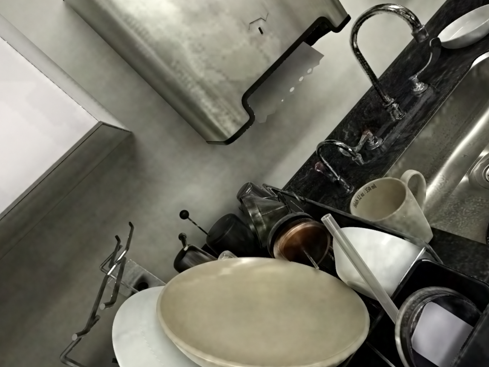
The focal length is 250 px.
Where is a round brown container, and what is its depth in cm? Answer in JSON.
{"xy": [295, 232], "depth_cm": 37.2}
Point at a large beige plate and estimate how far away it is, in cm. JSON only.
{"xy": [244, 299], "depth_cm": 31.9}
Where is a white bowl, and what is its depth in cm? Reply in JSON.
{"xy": [476, 23], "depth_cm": 72.9}
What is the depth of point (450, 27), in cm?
76.2
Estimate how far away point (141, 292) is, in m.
0.341
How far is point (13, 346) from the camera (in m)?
0.508
